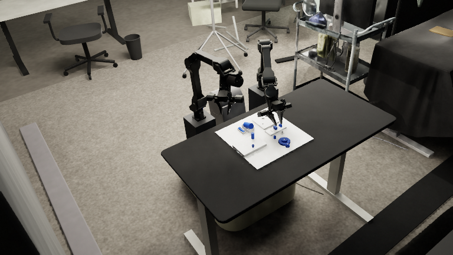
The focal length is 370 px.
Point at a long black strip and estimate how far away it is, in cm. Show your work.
Location: (413, 213)
Endpoints: (389, 204), (411, 231)
Apparent size = √((411 − 389)² + (231 − 204)²) = 35 px
Physical size ≈ 23.4 cm
Depth = focal length × physical size ÷ apparent size = 370 × 23.4 ÷ 35 = 247.4 cm
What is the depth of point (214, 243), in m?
2.090
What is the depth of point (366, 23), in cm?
274.6
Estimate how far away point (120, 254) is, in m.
2.437
